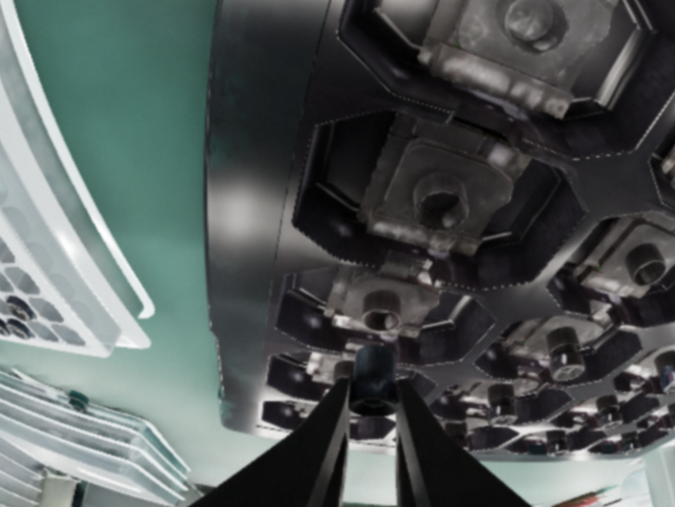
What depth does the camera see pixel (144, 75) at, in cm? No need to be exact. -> That's 10cm.
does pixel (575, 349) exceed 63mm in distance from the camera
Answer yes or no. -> yes
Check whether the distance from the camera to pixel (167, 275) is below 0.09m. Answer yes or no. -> no
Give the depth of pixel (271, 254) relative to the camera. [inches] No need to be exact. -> 5in or so.
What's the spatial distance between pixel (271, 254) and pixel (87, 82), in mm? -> Somewhere around 80mm.
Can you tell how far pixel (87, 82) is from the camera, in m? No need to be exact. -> I'd estimate 0.10m.
